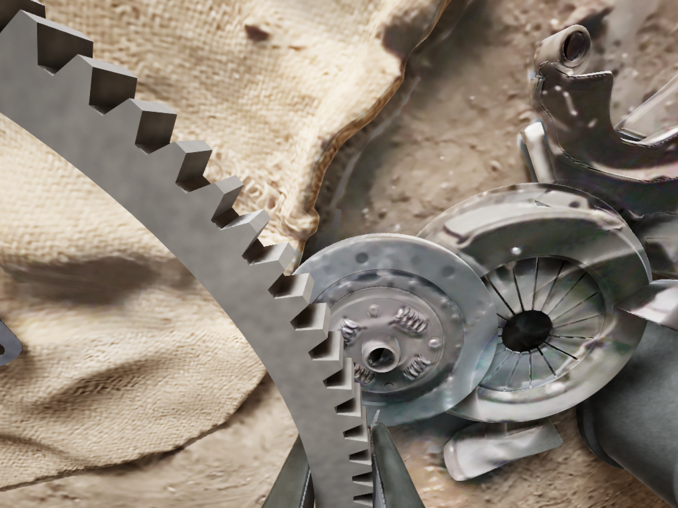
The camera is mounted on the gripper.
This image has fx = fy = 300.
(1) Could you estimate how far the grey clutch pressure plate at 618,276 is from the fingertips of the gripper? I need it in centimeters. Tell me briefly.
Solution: 25.6 cm in a straight line.
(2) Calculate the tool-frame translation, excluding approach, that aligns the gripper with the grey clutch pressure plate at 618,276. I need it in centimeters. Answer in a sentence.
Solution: The gripper should go 20.7 cm right and 1.4 cm down.
